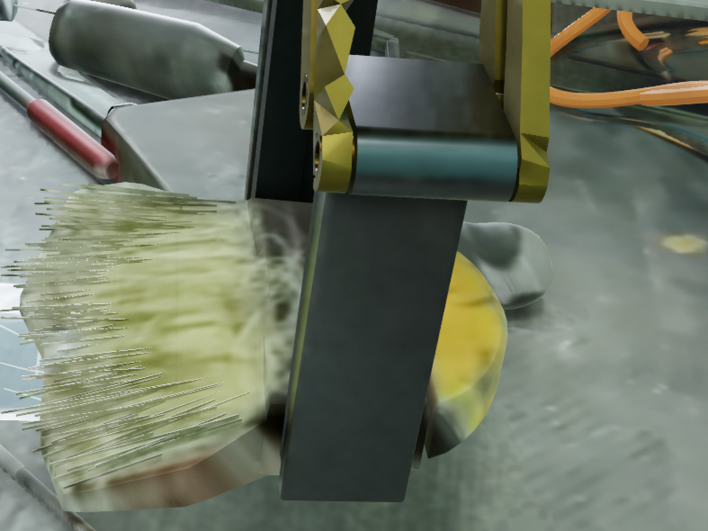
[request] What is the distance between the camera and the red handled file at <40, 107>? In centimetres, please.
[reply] 49.0 centimetres
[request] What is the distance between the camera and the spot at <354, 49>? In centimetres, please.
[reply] 32.8 centimetres
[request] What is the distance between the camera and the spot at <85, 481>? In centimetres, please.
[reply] 27.3 centimetres
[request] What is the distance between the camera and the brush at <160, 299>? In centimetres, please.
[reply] 31.2 centimetres
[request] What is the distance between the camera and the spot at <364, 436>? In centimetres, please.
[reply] 27.1 centimetres
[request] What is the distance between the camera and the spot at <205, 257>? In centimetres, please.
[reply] 32.3 centimetres
